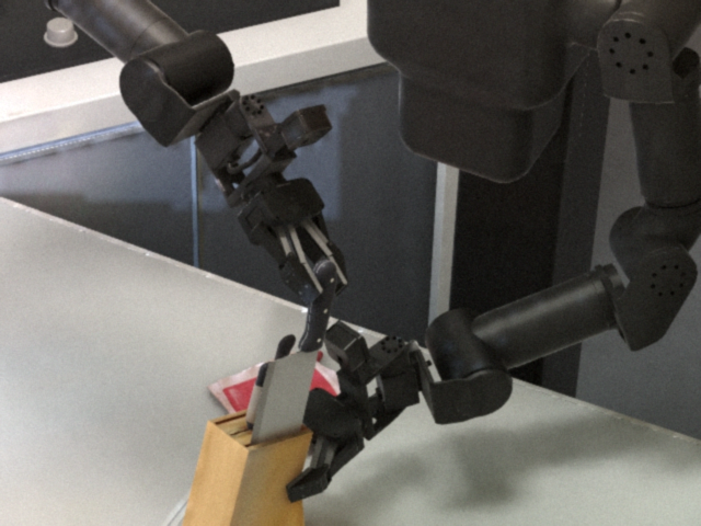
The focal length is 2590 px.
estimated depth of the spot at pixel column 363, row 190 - 3.98 m
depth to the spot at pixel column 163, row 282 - 3.50 m
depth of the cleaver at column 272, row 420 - 2.96 m
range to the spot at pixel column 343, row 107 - 3.86 m
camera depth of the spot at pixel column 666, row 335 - 4.51 m
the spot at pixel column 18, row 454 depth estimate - 3.24 m
